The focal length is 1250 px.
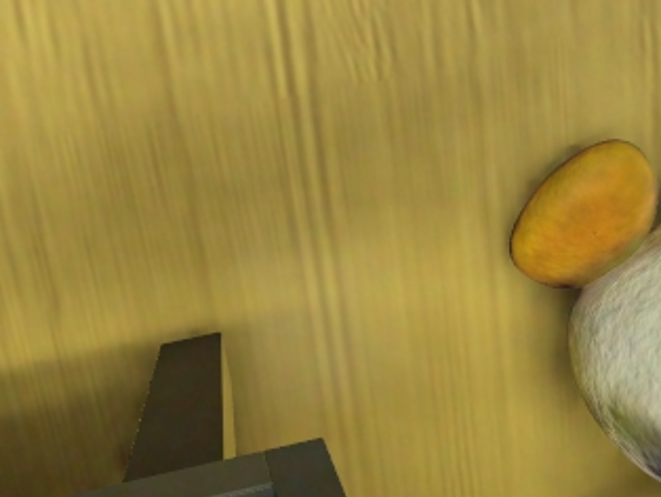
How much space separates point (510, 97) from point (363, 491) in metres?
0.15

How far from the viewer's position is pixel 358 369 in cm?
44.0

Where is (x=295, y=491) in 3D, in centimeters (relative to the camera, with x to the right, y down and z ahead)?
(-0.8, 5.7, 29.0)

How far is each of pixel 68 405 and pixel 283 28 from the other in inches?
5.72

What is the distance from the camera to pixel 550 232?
41.2 cm

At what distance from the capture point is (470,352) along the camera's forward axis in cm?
44.7

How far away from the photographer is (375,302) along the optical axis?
43.2 cm

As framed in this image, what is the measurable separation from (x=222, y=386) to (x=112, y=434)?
2.25 inches

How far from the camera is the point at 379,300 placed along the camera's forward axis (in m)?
0.43

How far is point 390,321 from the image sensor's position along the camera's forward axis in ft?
1.43

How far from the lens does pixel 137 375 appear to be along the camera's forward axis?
1.390 ft

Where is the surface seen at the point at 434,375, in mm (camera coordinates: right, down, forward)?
(37, 46, 447)

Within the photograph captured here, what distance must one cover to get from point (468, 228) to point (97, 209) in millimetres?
125

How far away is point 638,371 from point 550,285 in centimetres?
6.8

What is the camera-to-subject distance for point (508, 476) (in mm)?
470

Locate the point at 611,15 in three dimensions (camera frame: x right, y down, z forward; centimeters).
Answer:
(9.2, -7.6, 41.1)

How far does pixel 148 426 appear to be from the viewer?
0.38m

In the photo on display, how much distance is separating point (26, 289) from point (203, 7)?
10.7cm
